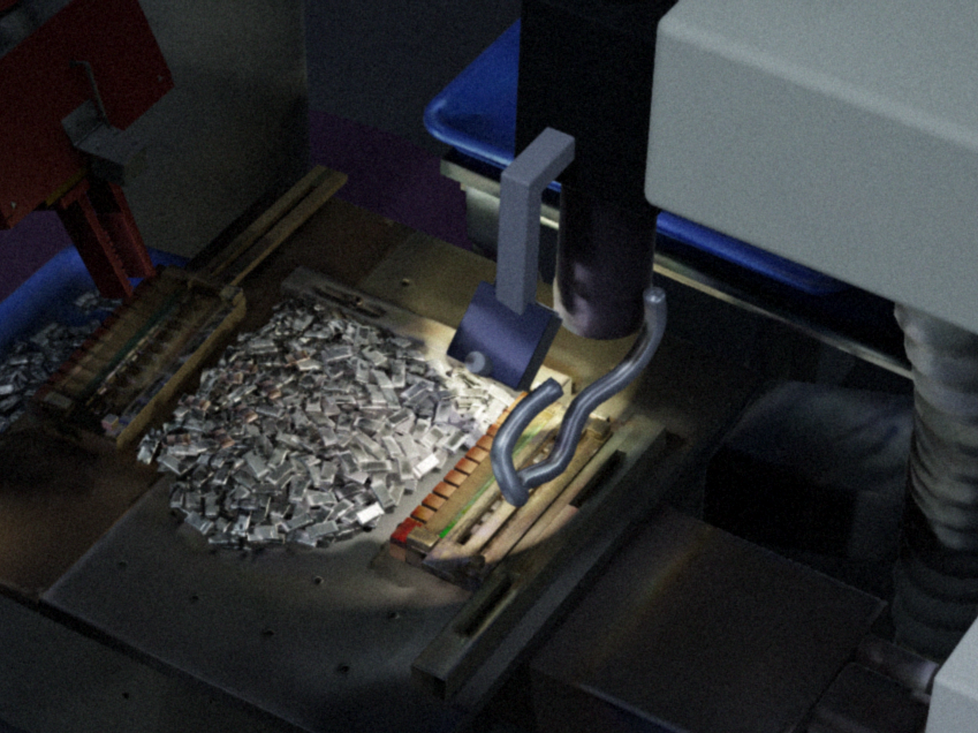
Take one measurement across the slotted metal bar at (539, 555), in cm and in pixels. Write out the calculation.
True size ≈ 2.8 cm
Edges: (520, 539), (557, 571)
Apparent size = √((557 - 520)² + (571 - 539)²) = 49 px
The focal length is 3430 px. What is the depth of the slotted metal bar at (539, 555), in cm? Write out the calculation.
Depth = focal length × true size / apparent size = 3430 × 2.8 / 49 = 196.0 cm
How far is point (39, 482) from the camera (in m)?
1.979
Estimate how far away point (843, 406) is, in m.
2.894
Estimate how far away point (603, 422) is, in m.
2.002
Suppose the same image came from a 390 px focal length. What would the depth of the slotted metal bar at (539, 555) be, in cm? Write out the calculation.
Depth = focal length × true size / apparent size = 390 × 2.8 / 49 = 22.3 cm
